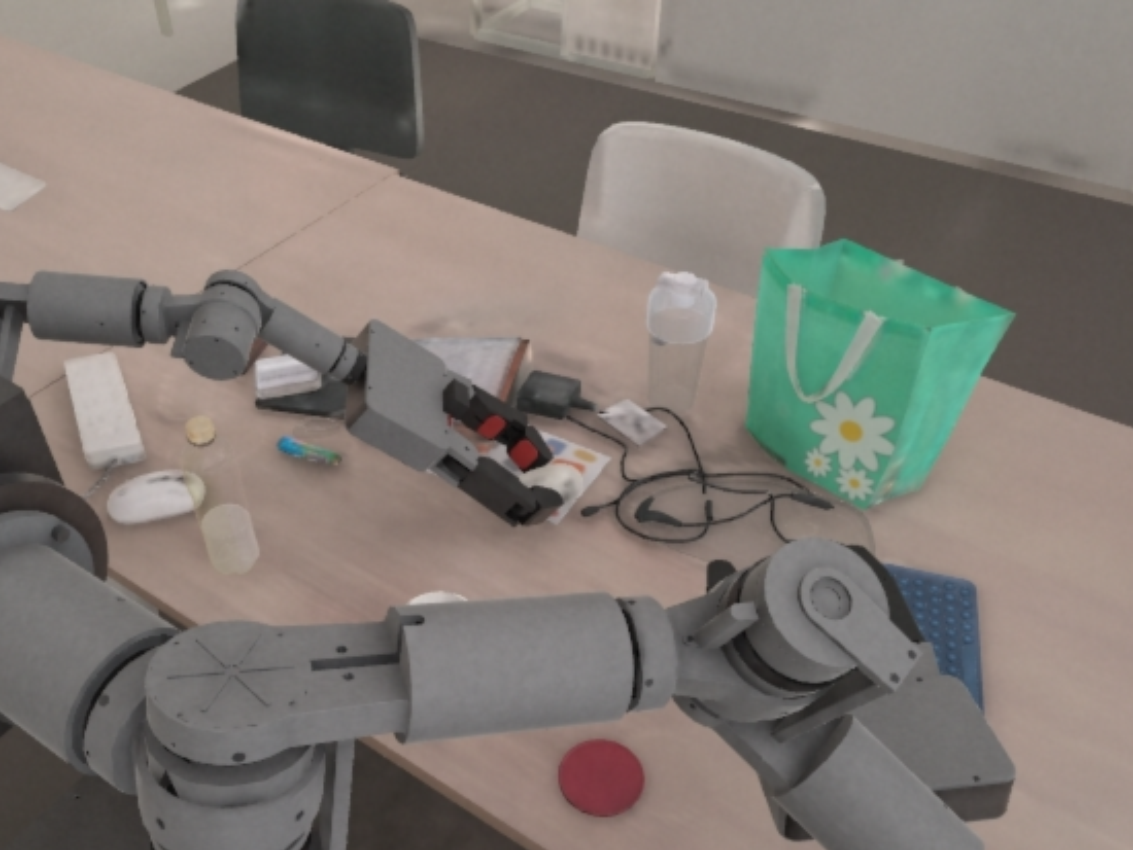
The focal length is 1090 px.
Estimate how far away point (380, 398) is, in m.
1.202
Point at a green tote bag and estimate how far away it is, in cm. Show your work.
Position in the image: (827, 402)
Edge pixels: (794, 473), (901, 259)
Apparent size = √((901 - 794)² + (473 - 259)²) = 239 px
Physical size ≈ 29.9 cm
Depth = focal length × physical size / apparent size = 1090 × 29.9 / 239 = 136.4 cm
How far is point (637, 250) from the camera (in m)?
1.977
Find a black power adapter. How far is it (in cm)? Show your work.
Position in the image: (567, 390)
Edge pixels: (520, 389), (597, 406)
Apparent size = √((597 - 520)² + (406 - 389)²) = 79 px
Physical size ≈ 11.0 cm
Depth = focal length × physical size / apparent size = 1090 × 11.0 / 79 = 151.8 cm
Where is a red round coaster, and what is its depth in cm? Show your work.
Position in the image: (581, 781)
Edge pixels: (558, 777), (644, 777)
Apparent size = 644 - 558 = 86 px
Physical size ≈ 8.7 cm
Depth = focal length × physical size / apparent size = 1090 × 8.7 / 86 = 110.3 cm
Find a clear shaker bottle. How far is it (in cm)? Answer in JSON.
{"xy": [666, 361], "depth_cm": 146.2}
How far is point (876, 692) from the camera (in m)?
0.577
